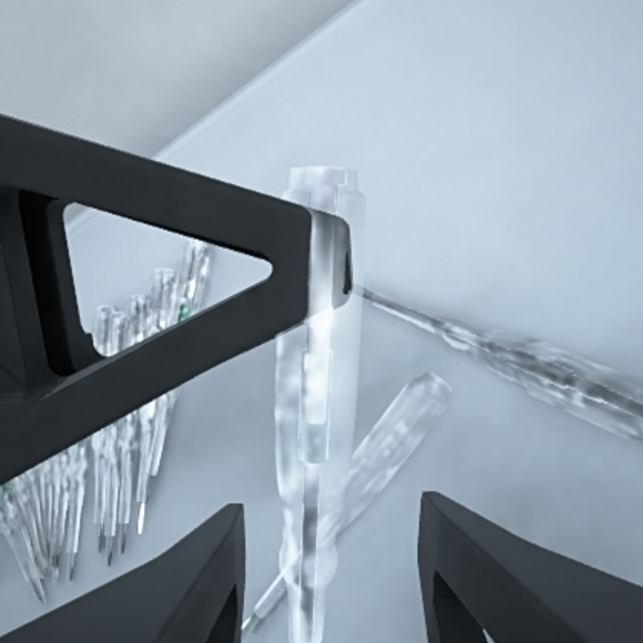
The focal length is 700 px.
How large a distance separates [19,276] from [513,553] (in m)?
0.09

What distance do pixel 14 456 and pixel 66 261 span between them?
0.158 ft

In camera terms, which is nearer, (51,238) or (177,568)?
(177,568)

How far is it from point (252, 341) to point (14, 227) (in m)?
0.05

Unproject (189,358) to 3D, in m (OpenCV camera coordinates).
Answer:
(-0.024, 0.007, 0.126)

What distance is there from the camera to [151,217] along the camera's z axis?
120 mm

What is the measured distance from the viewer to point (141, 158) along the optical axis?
0.391ft

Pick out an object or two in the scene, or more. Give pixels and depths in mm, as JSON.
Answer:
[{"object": "screwdriver tester", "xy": [323, 399], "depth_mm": 131}, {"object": "clear screwdriver", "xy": [382, 438], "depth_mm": 262}]

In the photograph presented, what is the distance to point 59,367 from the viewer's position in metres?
0.14

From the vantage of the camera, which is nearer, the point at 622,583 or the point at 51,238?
the point at 622,583

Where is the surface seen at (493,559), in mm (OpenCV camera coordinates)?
(20, 27, 78)

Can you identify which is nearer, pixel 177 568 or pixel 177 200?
pixel 177 568

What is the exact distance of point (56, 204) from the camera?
0.14 metres

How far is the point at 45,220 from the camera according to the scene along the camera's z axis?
0.14 meters

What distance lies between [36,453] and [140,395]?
0.066 feet

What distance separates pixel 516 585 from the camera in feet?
0.23

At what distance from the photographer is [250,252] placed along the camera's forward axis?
14.0cm

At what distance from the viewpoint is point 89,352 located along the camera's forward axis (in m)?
0.16
